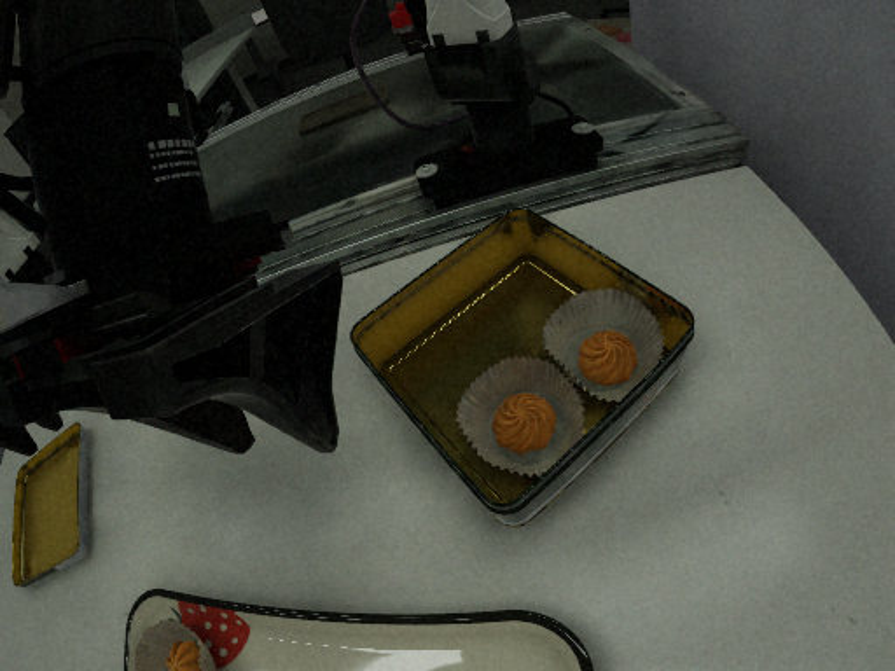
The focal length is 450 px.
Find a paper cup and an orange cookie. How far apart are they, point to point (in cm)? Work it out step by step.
Paper cup: at (493, 385), depth ~ 30.0 cm
Orange cookie: at (607, 359), depth ~ 28.6 cm
Offset across the image ~ 7.8 cm
Depth offset = 30.0 - 28.6 = 1.4 cm
Straight-line distance = sqrt(offset across the image**2 + depth offset**2) = sqrt(7.8**2 + 1.4**2) = 7.9 cm
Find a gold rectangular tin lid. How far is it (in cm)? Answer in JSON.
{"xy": [58, 486], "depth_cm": 37.6}
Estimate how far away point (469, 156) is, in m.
0.453
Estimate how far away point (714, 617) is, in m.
0.193
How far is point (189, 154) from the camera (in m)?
0.112
